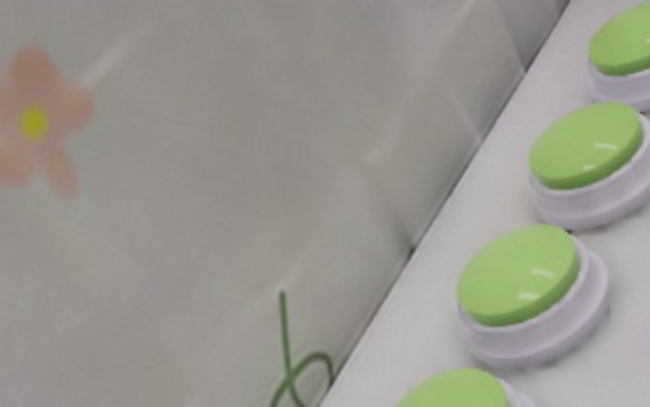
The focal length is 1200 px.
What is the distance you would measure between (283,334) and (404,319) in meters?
0.080

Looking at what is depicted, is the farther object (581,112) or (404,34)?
(404,34)

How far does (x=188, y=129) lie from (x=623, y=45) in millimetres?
291

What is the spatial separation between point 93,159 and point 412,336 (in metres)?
0.221

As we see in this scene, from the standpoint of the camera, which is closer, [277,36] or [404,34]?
[277,36]

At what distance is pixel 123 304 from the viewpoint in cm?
61.3

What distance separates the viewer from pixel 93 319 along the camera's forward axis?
0.598m

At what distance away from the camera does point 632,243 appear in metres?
0.670

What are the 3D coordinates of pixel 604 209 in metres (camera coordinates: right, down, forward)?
(0.162, 0.004, 0.689)

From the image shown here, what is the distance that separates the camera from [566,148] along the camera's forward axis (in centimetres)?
70.0

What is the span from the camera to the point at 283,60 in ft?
2.309

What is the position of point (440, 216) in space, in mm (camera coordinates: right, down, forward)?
(76, 8, 796)

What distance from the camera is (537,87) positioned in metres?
0.860

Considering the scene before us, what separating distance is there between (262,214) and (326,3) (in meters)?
0.142

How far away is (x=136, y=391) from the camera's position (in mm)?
614

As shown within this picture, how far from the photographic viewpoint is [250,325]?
0.675 meters

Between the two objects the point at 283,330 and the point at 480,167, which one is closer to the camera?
the point at 283,330
